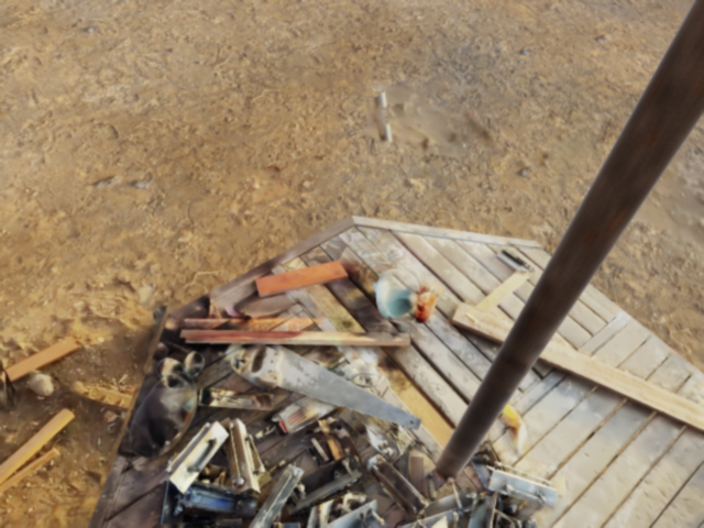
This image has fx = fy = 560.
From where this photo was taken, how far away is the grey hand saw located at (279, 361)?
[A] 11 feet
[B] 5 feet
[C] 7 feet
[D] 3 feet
[B] 5 feet
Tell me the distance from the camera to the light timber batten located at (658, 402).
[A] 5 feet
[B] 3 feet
[A] 5 feet
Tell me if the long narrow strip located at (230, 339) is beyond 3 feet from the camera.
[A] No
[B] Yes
[B] Yes
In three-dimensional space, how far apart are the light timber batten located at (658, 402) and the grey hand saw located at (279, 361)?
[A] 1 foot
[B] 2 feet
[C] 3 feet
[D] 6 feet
[C] 3 feet
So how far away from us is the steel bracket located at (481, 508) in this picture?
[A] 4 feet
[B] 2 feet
[A] 4 feet
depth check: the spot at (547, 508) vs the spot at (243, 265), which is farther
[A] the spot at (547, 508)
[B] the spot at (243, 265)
[B] the spot at (243, 265)
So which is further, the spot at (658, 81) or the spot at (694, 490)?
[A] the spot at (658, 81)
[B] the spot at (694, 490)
[B] the spot at (694, 490)
